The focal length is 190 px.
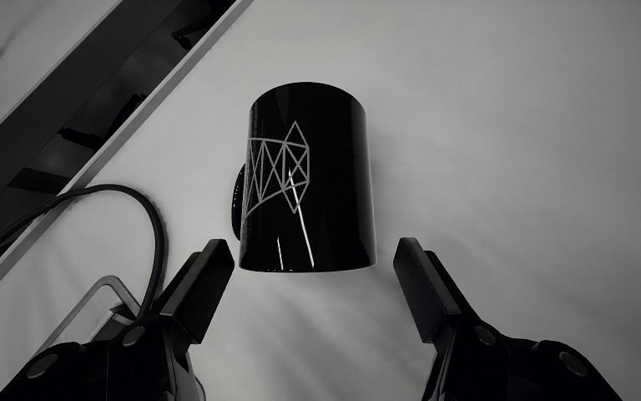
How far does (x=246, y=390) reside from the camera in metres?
0.149

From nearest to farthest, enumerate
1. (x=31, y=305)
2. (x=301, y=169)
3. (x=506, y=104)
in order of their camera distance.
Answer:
(x=301, y=169)
(x=506, y=104)
(x=31, y=305)

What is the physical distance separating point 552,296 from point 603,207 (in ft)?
0.251

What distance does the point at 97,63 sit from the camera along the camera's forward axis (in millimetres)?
269

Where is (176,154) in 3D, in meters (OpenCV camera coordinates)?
(-0.154, -0.049, 0.206)

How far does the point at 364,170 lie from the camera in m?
0.108

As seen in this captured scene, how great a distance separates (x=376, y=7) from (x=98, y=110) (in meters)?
1.913

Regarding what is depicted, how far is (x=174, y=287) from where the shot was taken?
7.4cm

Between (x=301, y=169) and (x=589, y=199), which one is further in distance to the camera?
(x=589, y=199)

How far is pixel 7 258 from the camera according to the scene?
0.652 ft

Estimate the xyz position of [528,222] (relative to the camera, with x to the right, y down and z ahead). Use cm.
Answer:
(15.7, 1.7, 14.6)

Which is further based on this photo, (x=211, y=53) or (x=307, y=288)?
(x=211, y=53)

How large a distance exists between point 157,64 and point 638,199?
6.504 ft

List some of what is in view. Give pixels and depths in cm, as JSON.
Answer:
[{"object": "black mug", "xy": [305, 205], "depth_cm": 8.7}]

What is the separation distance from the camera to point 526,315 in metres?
0.134

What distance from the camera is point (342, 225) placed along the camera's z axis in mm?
90

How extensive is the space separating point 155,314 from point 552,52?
32.9 cm

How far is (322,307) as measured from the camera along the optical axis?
6.05 inches
